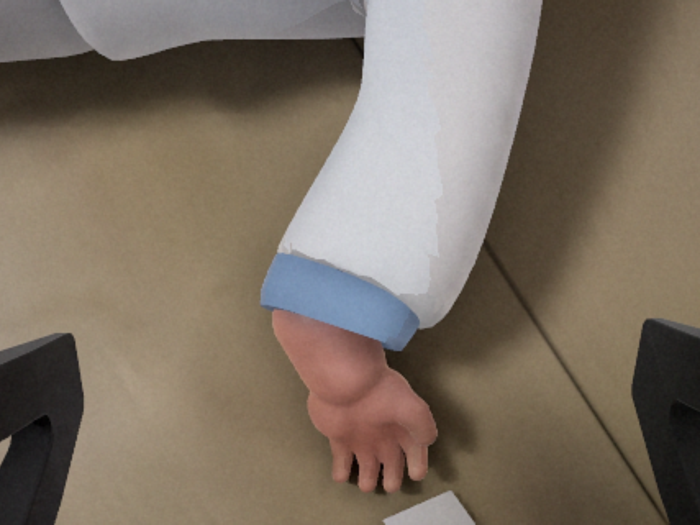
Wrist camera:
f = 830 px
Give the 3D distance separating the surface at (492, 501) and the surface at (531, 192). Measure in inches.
4.1
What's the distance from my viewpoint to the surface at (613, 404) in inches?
10.9
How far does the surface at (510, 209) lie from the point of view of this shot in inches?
11.5
